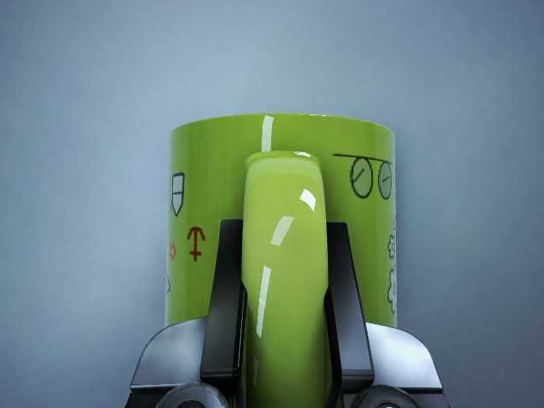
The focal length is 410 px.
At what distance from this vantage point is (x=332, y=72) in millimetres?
200

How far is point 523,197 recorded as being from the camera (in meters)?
0.196

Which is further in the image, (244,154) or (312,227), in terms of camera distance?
(244,154)

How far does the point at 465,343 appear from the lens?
195 millimetres

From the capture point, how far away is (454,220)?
0.645 feet

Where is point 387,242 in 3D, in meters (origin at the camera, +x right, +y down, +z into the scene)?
(0.037, 0.012, 0.130)

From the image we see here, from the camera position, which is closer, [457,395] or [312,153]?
[312,153]

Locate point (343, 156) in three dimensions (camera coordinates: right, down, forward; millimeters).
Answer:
(21, -14, 118)

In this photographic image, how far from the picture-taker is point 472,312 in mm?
195

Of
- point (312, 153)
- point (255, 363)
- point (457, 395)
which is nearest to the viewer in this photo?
point (255, 363)

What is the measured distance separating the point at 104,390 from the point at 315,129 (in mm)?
167

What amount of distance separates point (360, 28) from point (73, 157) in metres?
0.154

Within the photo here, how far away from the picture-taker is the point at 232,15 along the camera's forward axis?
0.662ft

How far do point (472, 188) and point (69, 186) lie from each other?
196mm

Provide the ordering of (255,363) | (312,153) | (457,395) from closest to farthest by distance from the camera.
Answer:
1. (255,363)
2. (312,153)
3. (457,395)

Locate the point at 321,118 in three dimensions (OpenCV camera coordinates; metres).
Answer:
(0.014, -0.024, 0.117)

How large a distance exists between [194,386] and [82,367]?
0.546 feet

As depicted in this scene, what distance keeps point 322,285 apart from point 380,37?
0.527ft

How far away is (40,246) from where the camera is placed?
201 millimetres

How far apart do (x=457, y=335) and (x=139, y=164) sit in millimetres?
174

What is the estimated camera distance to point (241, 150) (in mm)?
117

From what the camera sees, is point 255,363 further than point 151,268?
No

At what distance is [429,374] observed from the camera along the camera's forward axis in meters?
0.070
